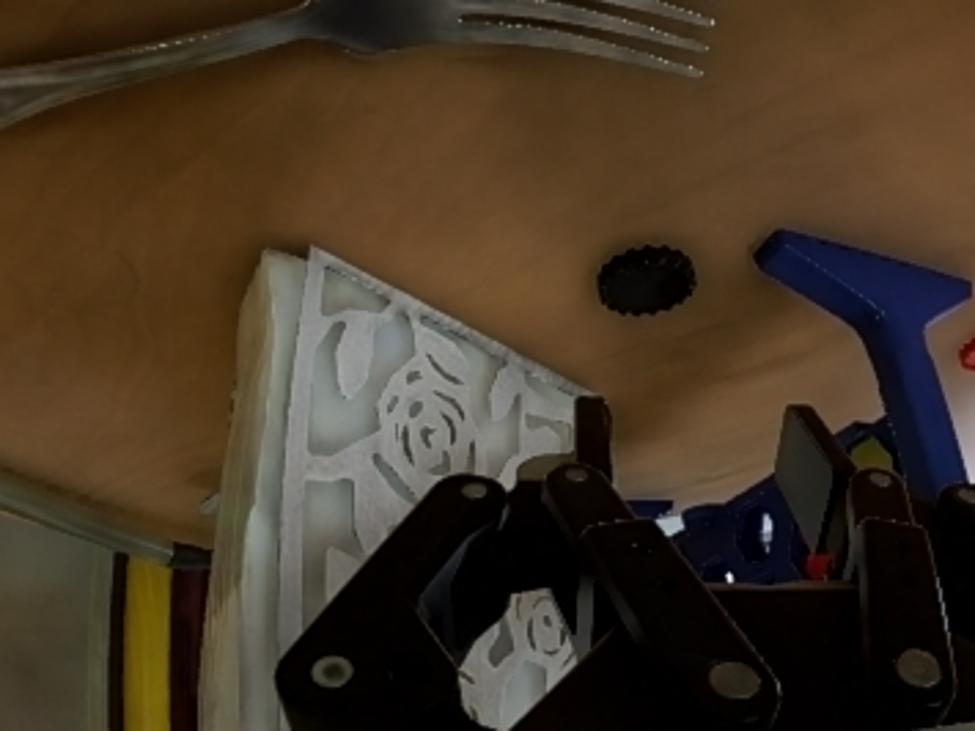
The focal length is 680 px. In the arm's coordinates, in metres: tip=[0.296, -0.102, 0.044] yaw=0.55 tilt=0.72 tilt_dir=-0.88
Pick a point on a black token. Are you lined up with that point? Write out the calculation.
Black token: pixel (635, 292)
Spot straight below the gripper: (652, 237)
Offset right in the image ≈ -0.004 m
Offset up in the image ≈ -0.021 m
Image right, in the arm's axes = (cos(yaw), sin(yaw)) = (cos(0.55), sin(0.55)) = (0.853, 0.523)
Image up, in the arm's axes = (-sin(yaw), cos(yaw)) = (-0.523, 0.853)
Move = offset right × image right + offset up × image up = -0.004 × (0.853, 0.523) + (-0.021) × (-0.523, 0.853) = (0.008, -0.020) m
Goal = tip + move = (0.296, -0.102) + (0.008, -0.020) = (0.304, -0.122) m
Length of the move = √(0.008² + (-0.020)²) = 0.022 m
Lined up (within 0.02 m)? 0.022 ≥ 0.02, so no
